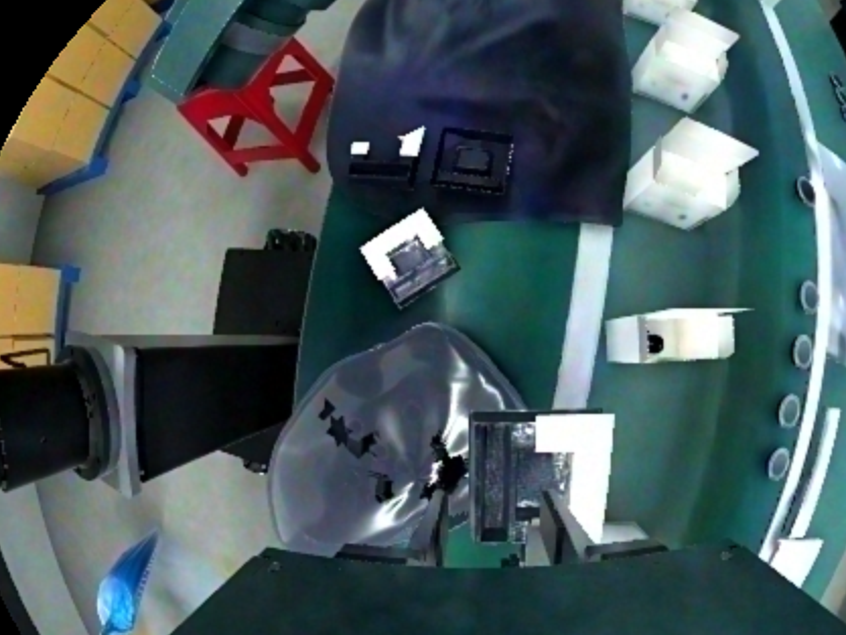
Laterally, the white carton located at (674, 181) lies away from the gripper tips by 24.4 centimetres right.
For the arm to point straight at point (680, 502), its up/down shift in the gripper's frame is 13.0 centimetres down.
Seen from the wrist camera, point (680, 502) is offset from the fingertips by 28.1 centimetres right.
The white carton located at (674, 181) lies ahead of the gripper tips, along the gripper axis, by 21.9 centimetres.
